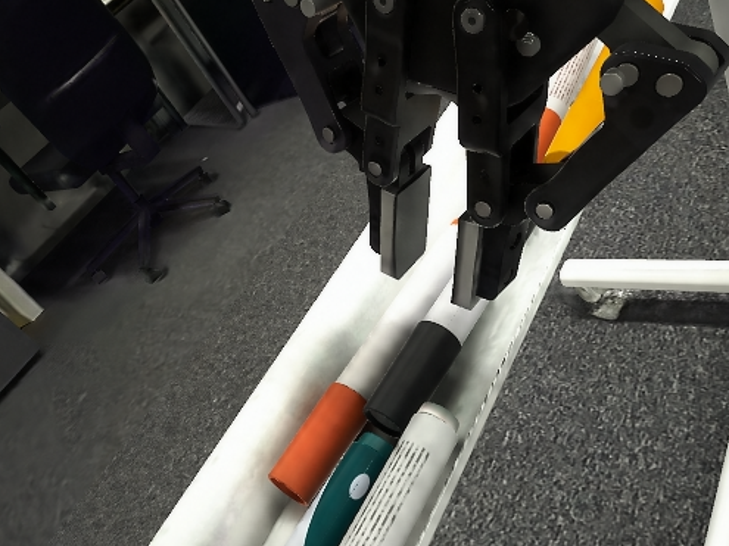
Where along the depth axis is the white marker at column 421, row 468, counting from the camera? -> 8.6 inches
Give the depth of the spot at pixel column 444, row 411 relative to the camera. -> 9.0 inches
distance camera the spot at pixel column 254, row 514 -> 9.9 inches
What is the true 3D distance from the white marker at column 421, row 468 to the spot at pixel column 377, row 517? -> 0.8 inches
